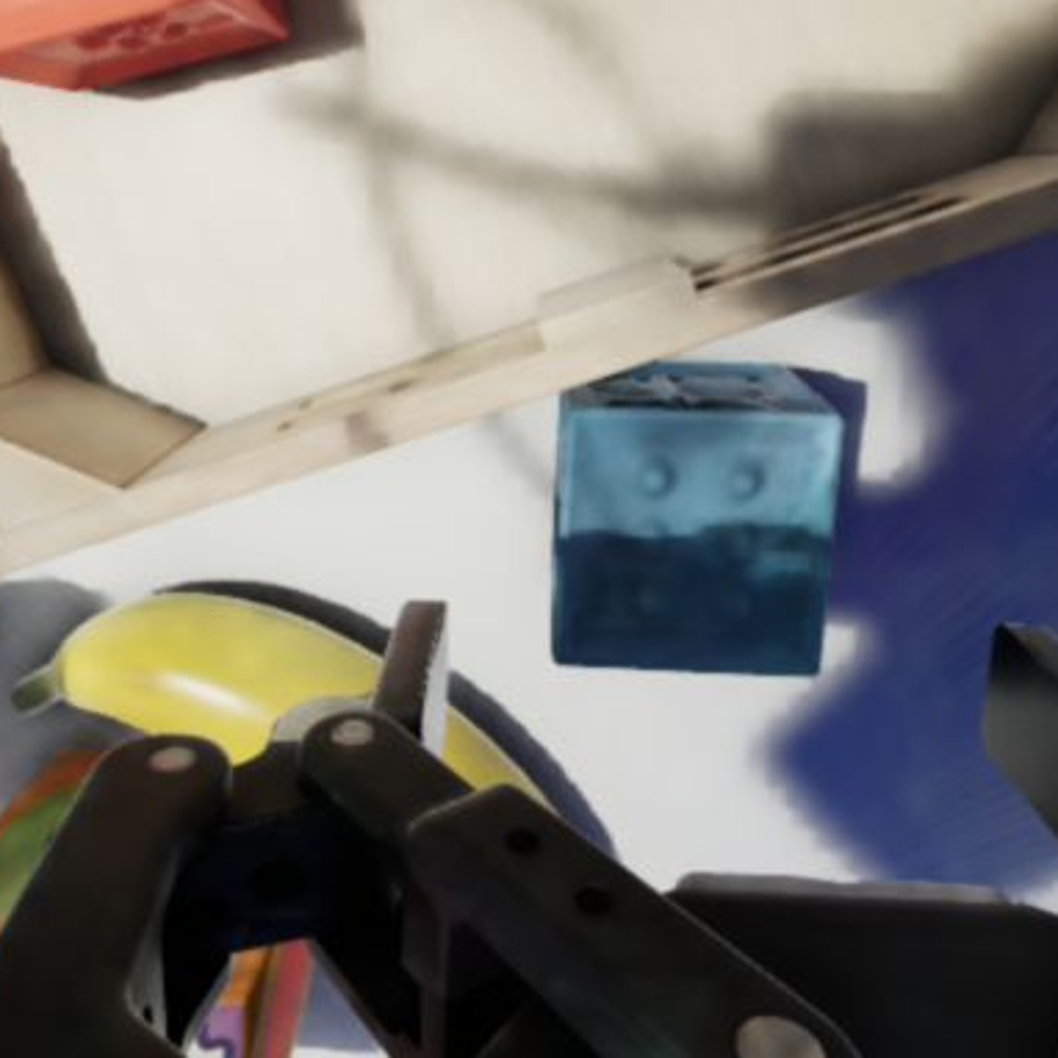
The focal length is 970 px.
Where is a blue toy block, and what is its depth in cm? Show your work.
Location: (724, 571)
Edge pixels: (554, 509), (833, 523)
Apparent span = √((833 − 554)² + (523 − 509)²) = 279 px
Actual span ≈ 5.4 cm
Distance = focal length × actual span ÷ apparent span = 970 × 5.4 ÷ 279 = 18.8 cm
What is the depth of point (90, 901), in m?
0.081
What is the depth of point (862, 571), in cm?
24.5
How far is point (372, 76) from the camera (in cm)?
22.0
